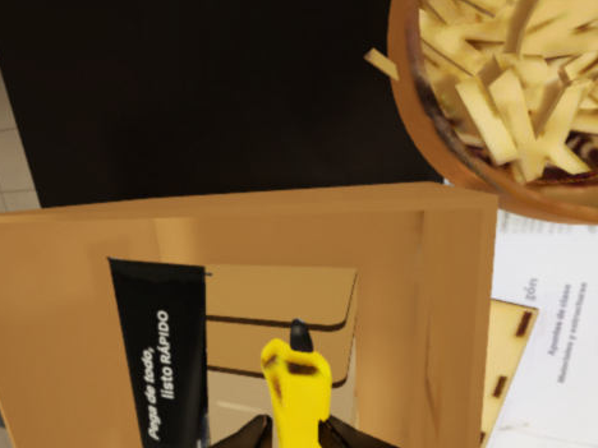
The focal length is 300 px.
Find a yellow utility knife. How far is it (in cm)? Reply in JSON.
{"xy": [289, 382], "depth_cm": 10.6}
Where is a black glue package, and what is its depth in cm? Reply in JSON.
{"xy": [155, 292], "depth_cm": 12.1}
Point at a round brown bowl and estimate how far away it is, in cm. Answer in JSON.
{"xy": [452, 156], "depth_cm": 11.2}
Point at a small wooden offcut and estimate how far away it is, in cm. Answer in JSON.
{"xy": [515, 105], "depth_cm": 10.9}
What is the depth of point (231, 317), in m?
0.128
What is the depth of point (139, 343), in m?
0.128
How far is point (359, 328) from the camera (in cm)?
18.6
